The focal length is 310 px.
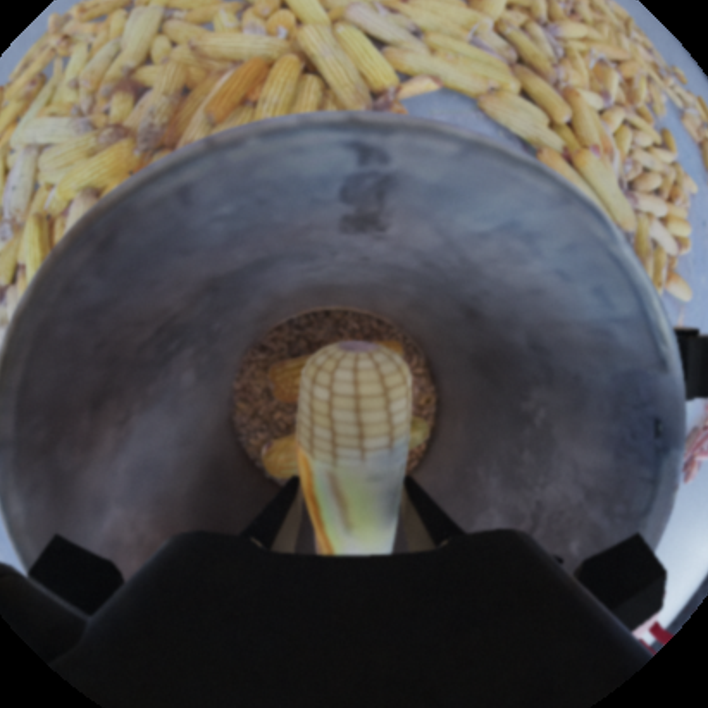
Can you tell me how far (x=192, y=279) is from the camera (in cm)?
10.9

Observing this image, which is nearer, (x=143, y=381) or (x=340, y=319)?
(x=143, y=381)

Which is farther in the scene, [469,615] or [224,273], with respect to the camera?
[224,273]

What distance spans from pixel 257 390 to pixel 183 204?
31.5 centimetres

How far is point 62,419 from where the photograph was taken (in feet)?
0.265

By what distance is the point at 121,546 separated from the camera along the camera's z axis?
11.8cm

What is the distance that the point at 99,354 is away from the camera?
89mm

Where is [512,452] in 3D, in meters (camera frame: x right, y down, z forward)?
(0.132, 0.083, 0.225)

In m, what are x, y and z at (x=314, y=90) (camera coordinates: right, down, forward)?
(-0.057, -0.391, 0.334)

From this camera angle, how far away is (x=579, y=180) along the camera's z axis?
0.382 m

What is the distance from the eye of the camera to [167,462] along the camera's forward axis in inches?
7.72

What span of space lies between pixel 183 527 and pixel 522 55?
91.1 centimetres

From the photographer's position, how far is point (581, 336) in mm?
120

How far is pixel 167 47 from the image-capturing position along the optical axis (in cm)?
28.7

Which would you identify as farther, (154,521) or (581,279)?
(154,521)

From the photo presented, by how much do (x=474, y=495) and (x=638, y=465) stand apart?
6.92 inches

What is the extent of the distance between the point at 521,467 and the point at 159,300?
0.263 metres

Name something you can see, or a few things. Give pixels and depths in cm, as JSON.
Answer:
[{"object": "loose brown kernels", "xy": [317, 329], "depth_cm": 36.8}, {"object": "straight yellow corn ear", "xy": [359, 54], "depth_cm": 32.7}]
